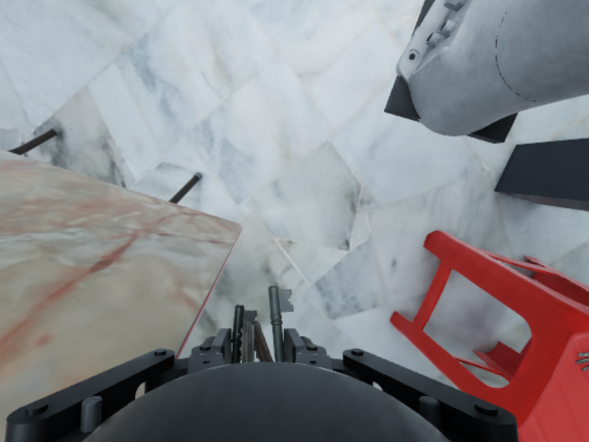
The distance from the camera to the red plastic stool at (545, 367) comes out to 55.8 cm.
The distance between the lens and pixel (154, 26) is 77.4 cm.
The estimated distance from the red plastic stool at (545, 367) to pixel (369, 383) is 62.8 cm.
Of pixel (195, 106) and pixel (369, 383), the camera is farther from pixel (195, 106).
